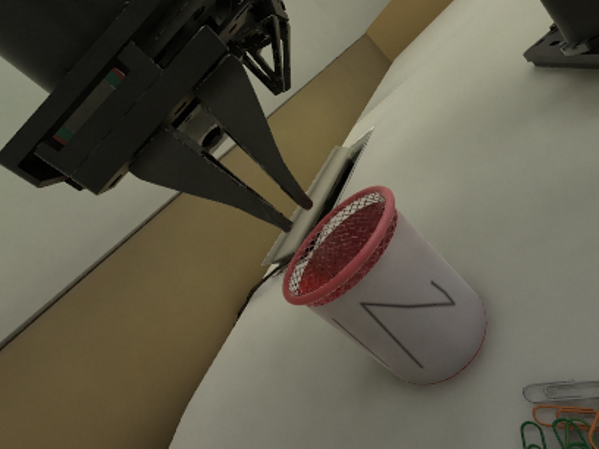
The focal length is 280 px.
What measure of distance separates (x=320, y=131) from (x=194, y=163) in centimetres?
98.6

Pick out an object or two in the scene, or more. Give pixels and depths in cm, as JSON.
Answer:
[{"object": "pink rimmed white cup", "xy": [386, 298], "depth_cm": 14.3}, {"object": "grey paper clip", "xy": [571, 382], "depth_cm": 12.0}]

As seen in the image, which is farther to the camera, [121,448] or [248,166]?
[248,166]

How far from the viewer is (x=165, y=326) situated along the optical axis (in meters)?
0.496

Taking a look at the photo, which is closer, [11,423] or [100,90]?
[100,90]

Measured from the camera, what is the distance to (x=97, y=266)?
0.473m

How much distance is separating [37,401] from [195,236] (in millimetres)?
328

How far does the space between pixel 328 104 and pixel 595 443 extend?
118.0 centimetres

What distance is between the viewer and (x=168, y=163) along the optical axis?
0.323 feet

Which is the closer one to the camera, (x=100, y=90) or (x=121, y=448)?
(x=100, y=90)

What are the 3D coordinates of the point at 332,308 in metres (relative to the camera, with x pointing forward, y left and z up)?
(0.151, -0.018, -0.045)

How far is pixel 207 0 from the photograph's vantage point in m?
0.093

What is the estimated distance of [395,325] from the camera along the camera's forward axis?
14.9 centimetres

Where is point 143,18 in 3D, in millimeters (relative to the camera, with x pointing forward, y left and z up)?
(83, 47, 63)

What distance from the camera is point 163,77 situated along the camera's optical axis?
0.289 feet

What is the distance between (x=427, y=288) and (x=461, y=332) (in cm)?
3.4

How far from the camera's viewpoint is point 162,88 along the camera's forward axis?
0.089 meters

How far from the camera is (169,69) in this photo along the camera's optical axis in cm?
8.8
